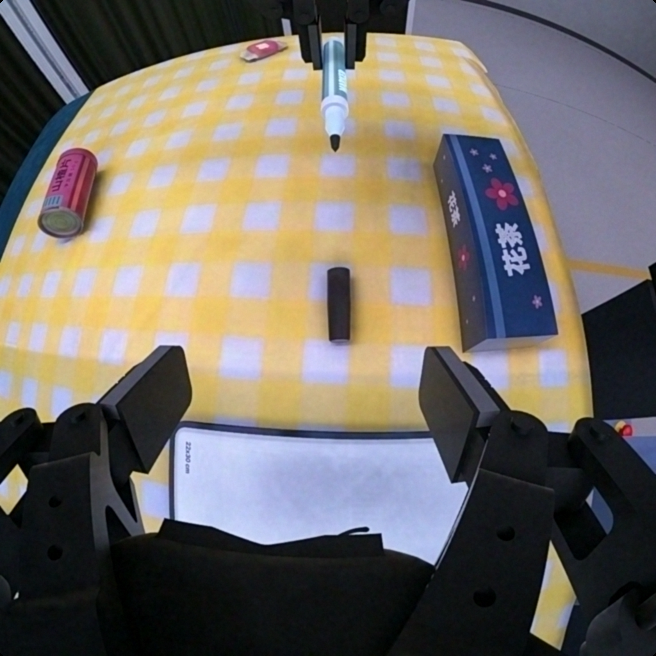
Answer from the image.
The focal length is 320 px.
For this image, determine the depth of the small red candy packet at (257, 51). 29.4 cm
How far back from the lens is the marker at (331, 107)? 14.3 cm
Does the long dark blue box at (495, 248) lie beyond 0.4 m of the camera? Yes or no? no
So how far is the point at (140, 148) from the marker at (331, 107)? 25.5 cm
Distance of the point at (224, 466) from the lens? 18.0 cm
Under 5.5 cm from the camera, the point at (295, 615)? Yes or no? yes
